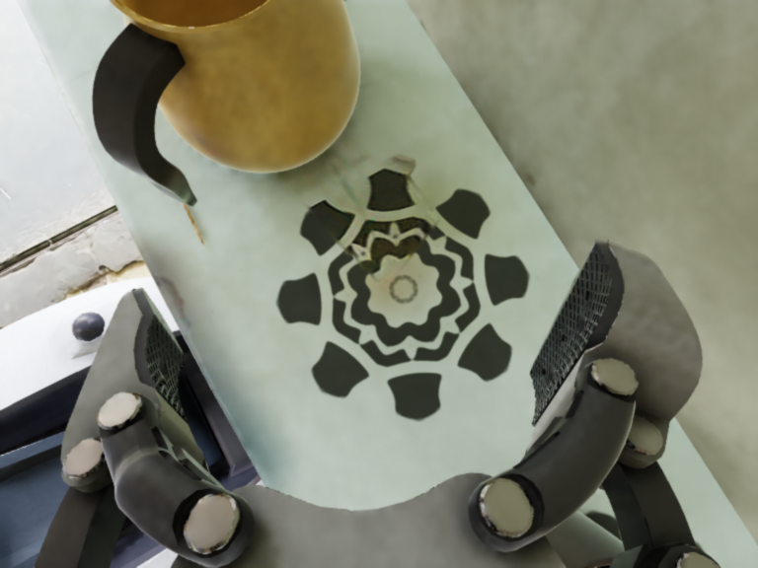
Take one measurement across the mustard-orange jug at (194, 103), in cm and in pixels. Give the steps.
Actual size: about 13.6 cm
Endpoints: (92, 103), (356, 103)
Apparent size = 356 - 92 = 264 px
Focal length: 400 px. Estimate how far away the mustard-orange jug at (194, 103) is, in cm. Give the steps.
Distance from the camera = focal length * actual size / apparent size = 400 * 13.6 / 264 = 20.6 cm
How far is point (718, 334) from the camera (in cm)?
19.5
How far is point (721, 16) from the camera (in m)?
0.13
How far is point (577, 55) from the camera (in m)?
0.19
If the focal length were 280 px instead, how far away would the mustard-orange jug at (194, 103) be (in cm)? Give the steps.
Distance from the camera = focal length * actual size / apparent size = 280 * 13.6 / 264 = 14.4 cm
